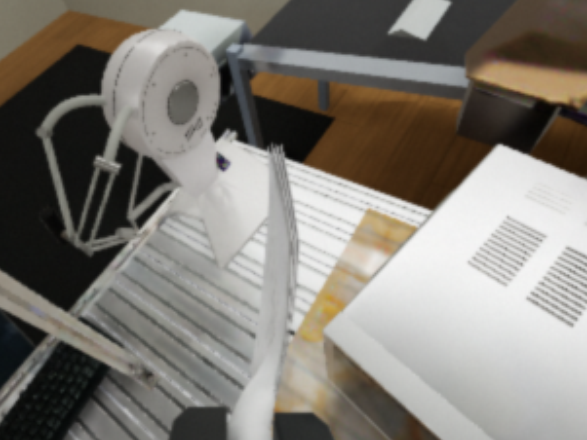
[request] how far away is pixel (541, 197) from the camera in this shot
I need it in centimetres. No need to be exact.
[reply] 46 centimetres.
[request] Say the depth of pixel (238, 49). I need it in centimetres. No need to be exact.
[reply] 118 centimetres.
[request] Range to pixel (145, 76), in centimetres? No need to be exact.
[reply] 53 centimetres.
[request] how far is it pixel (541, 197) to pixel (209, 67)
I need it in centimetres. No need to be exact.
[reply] 51 centimetres.
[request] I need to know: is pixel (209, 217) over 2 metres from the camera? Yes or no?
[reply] No.
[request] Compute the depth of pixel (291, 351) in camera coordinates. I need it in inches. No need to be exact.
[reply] 26 inches.
